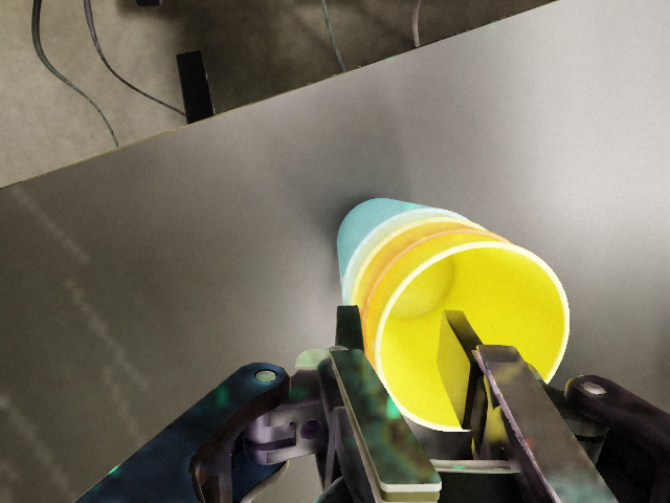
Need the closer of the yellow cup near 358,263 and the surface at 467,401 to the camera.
The surface at 467,401.
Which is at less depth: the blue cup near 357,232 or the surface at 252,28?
The blue cup near 357,232.
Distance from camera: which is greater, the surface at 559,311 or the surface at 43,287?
The surface at 43,287.
